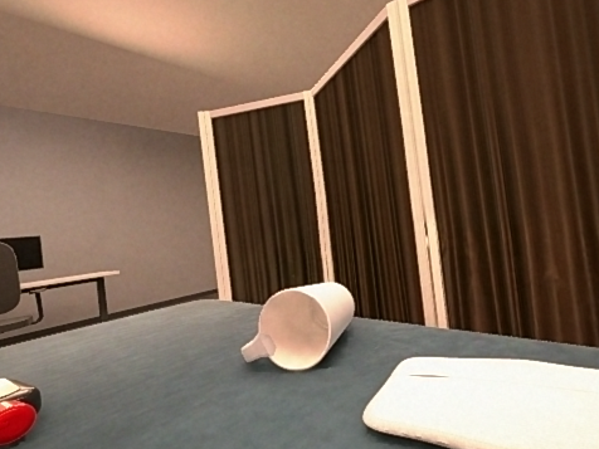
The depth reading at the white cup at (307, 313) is 16.0 in.
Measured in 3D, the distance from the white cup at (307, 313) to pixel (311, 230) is 33.4 in.
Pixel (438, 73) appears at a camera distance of 26.6 in.
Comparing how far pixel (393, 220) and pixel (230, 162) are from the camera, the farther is pixel (230, 162).
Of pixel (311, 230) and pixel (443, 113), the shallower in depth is pixel (443, 113).
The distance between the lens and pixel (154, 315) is 30.1 in.
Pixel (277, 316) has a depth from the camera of 13.8 in.
